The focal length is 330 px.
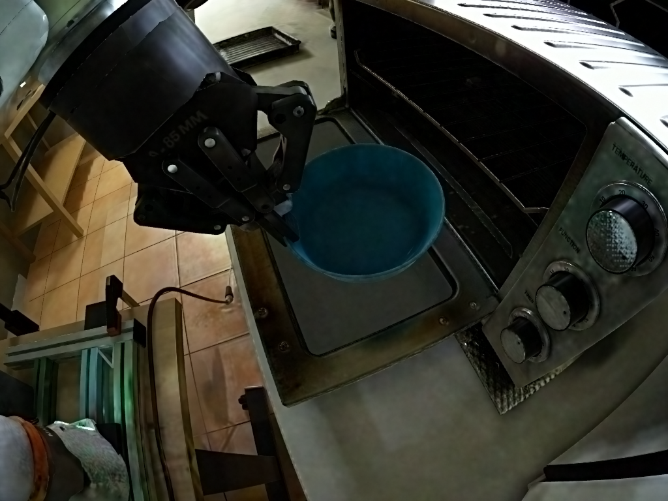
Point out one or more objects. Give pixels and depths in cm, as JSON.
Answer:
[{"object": "baking tray", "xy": [269, 42], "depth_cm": 85.6}, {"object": "blue bowl", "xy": [388, 198], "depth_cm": 26.5}]

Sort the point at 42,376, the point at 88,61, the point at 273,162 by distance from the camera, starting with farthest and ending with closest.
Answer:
the point at 42,376 → the point at 273,162 → the point at 88,61

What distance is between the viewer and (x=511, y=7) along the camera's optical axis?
0.195m

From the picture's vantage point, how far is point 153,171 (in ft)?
0.498

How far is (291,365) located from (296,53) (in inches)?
32.26

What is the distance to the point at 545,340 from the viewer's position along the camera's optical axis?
0.182 meters

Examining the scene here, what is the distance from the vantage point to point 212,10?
4.737ft

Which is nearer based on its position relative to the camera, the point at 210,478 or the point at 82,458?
the point at 82,458

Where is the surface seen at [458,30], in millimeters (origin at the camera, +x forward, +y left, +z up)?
(170, -82, 144)

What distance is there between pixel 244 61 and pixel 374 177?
26.53 inches

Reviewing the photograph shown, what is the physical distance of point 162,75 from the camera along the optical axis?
0.327ft

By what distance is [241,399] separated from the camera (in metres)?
1.073

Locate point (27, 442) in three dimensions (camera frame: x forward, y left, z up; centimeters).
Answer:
(19.3, 32.4, -20.3)

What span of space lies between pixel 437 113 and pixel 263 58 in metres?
0.553

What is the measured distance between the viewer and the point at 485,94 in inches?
16.56

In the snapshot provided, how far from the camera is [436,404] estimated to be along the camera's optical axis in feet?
0.878

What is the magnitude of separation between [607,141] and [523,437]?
0.870ft

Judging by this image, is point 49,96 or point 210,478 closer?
point 49,96
